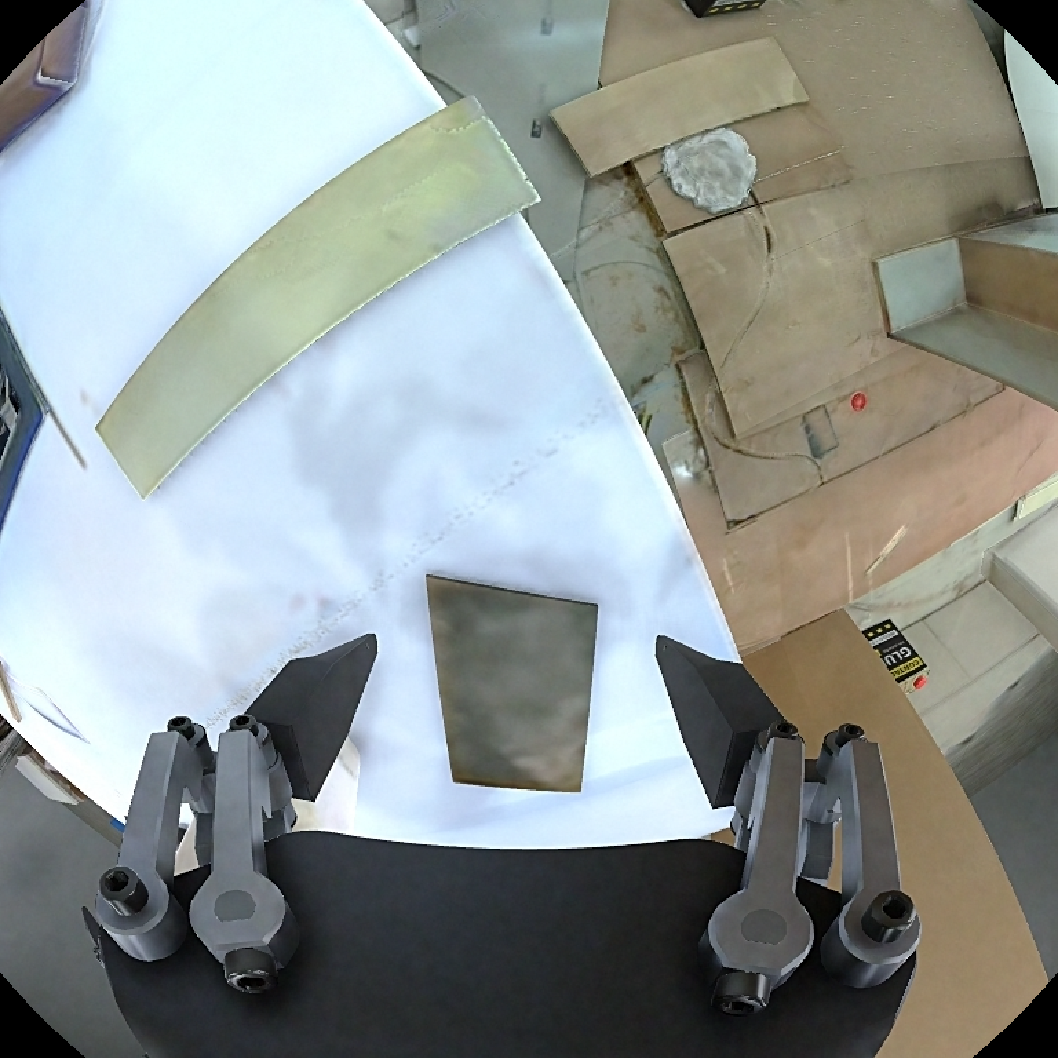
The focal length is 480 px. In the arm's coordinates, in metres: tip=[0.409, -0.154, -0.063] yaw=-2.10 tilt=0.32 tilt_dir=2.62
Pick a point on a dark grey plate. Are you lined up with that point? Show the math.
Dark grey plate: pixel (524, 690)
Spot straight below the gripper: (517, 632)
Gap right in the image ≈ 0.002 m
Gap up in the image ≈ -0.028 m
Image right, in the arm's axes = (cos(yaw), sin(yaw)) = (cos(-2.10), sin(-2.10)) = (-0.505, -0.863)
Image up, in the arm's axes = (-sin(yaw), cos(yaw)) = (0.863, -0.505)
Move = gap right * image right + gap up * image up = 0.002 * (-0.505, -0.863) + (-0.028) * (0.863, -0.505) = (-0.025, 0.012) m
Goal = tip + move = (0.409, -0.154) + (-0.025, 0.012) = (0.384, -0.142) m
Length of the move = sqrt((-0.025)^2 + 0.012^2) = 0.028 m
Lined up (within 0.02 m)? 0.028 >= 0.02, so no
